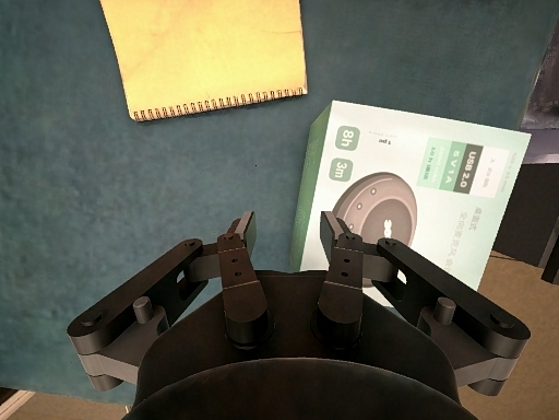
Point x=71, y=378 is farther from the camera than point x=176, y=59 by 8.8 centimetres.
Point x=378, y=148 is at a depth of 17.4 centimetres.
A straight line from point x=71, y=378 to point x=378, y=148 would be 52.2 centimetres long.
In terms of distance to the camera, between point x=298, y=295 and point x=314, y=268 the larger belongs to point x=314, y=268.
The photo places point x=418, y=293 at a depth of 8.6 centimetres.
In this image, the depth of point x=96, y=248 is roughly 29.4 centimetres.
